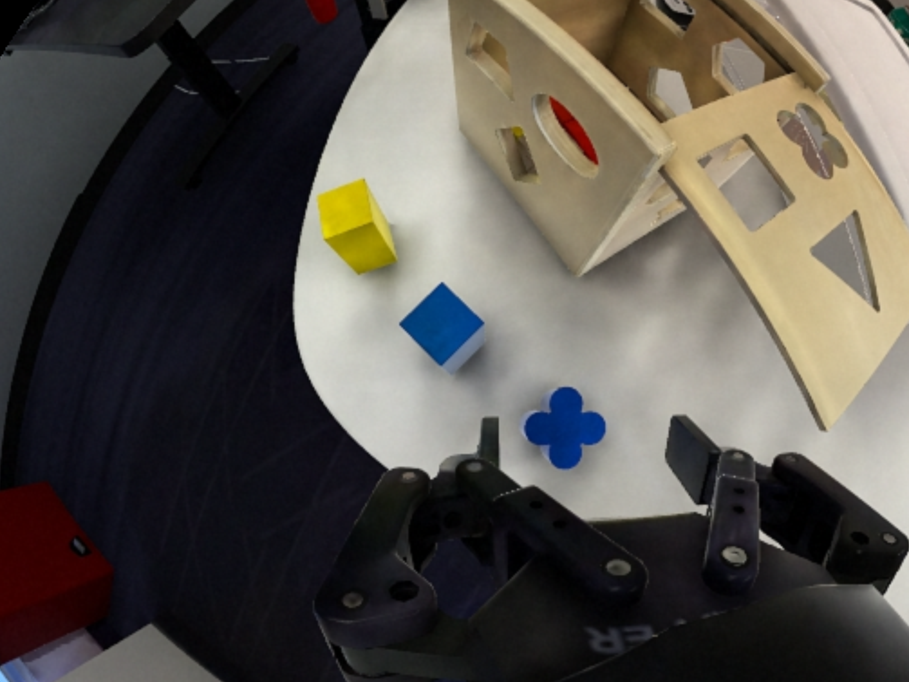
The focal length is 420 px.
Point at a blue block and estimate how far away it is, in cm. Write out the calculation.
Pixel: (445, 337)
Endpoints: (424, 349), (467, 306)
Span in pixels = √((467 - 424)² + (349 - 306)²) = 61 px
Real span ≈ 2.9 cm
Distance from the camera = focal length × real span / span in pixels = 420 × 2.9 / 61 = 20.0 cm
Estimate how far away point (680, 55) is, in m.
0.200
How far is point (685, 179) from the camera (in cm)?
13.1
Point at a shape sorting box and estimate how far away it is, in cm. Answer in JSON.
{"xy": [553, 28], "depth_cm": 12.1}
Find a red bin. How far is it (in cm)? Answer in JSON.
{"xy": [82, 554], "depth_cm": 76.8}
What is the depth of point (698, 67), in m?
0.196
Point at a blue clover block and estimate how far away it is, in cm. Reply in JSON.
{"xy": [564, 440], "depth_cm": 21.2}
